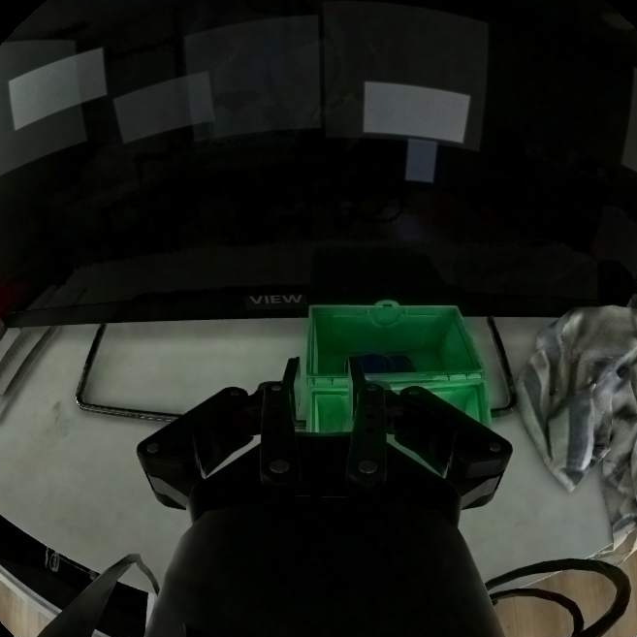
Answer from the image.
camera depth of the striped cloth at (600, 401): 19 centimetres
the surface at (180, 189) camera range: 20 centimetres
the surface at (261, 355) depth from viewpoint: 30 centimetres
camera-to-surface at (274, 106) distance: 17 centimetres
